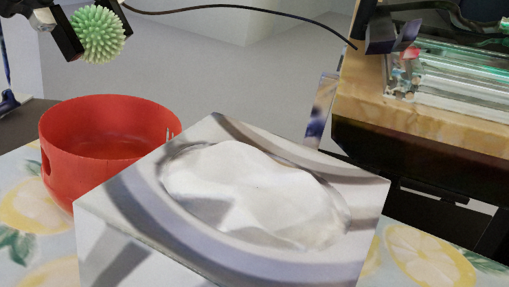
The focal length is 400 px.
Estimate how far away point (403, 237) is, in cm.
36.8
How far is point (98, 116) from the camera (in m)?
0.40
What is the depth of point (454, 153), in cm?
49.0
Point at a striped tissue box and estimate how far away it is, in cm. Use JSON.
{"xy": [284, 243], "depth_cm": 15.3}
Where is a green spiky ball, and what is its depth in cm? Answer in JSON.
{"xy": [100, 43], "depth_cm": 28.8}
